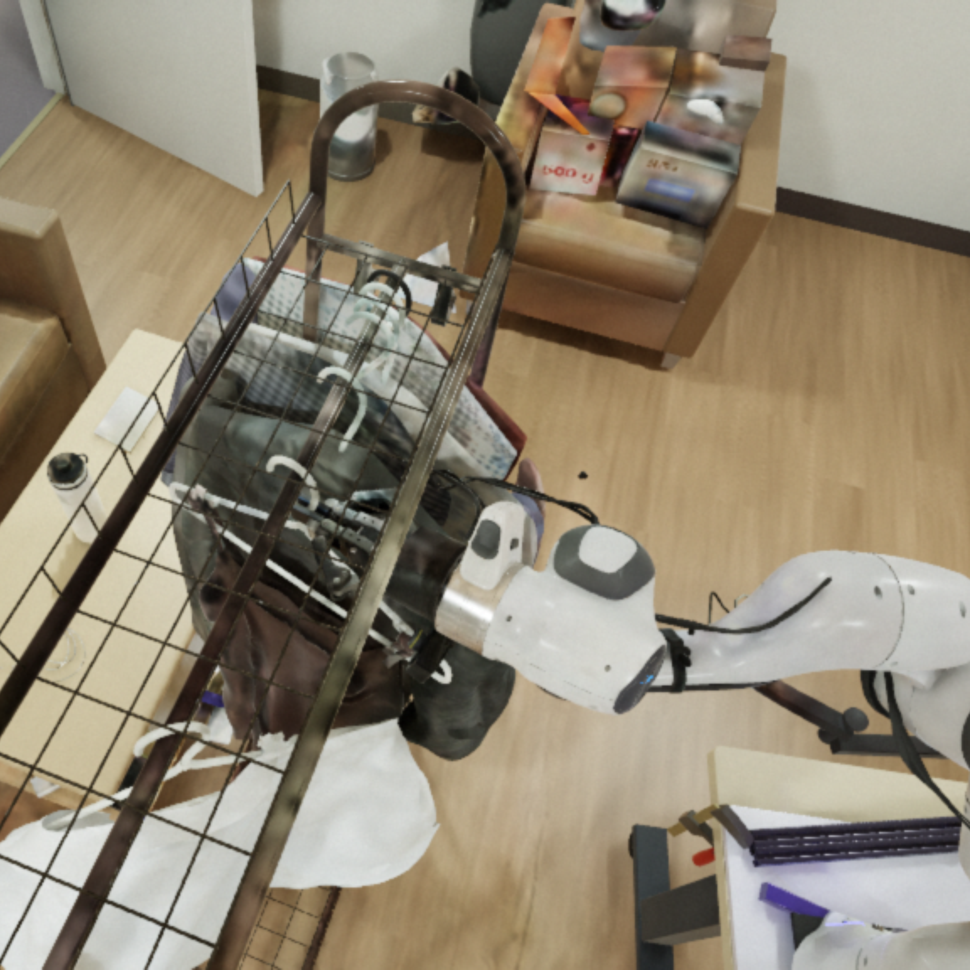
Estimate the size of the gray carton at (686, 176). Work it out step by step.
Physical span ≈ 28.0 cm
Edge pixels: (628, 160), (728, 188)
Apparent span = √((728 − 628)² + (188 − 160)²) = 104 px
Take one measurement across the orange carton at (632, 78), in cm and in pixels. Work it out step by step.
Physical span ≈ 22.8 cm
Edge pixels: (621, 125), (640, 47)
Apparent span = √((640 − 621)² + (125 − 47)²) = 80 px
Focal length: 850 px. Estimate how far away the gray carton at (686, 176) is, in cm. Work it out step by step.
Depth = focal length × physical span / apparent span = 850 × 28.0 / 104 = 228.8 cm
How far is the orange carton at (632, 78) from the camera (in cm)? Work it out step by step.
Depth = focal length × physical span / apparent span = 850 × 22.8 / 80 = 242.2 cm
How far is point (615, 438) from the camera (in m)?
2.62
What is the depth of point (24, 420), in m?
2.16
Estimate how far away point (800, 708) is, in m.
1.04
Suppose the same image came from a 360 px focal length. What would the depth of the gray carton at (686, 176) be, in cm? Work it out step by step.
Depth = focal length × physical span / apparent span = 360 × 28.0 / 104 = 96.9 cm
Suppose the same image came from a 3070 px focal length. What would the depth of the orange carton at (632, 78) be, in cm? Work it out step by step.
Depth = focal length × physical span / apparent span = 3070 × 22.8 / 80 = 875.0 cm
